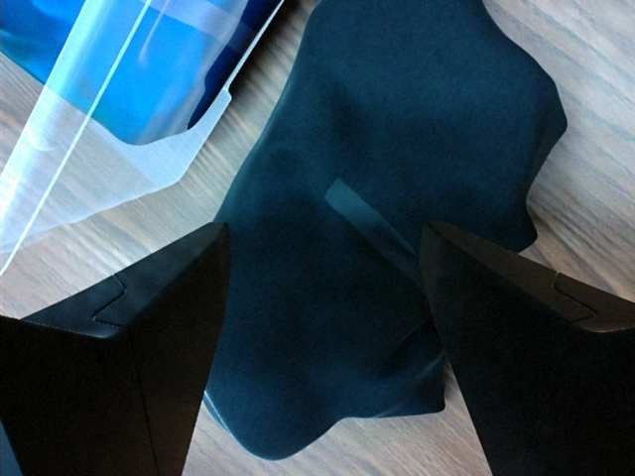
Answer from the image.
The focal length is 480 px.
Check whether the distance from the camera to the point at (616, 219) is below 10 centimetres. no
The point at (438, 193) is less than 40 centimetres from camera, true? yes
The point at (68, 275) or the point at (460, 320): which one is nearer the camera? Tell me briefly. The point at (460, 320) is nearer the lens.
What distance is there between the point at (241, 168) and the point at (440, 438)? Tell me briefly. I get 18.1 centimetres.
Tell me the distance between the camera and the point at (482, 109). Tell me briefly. I'd estimate 19.2 centimetres.
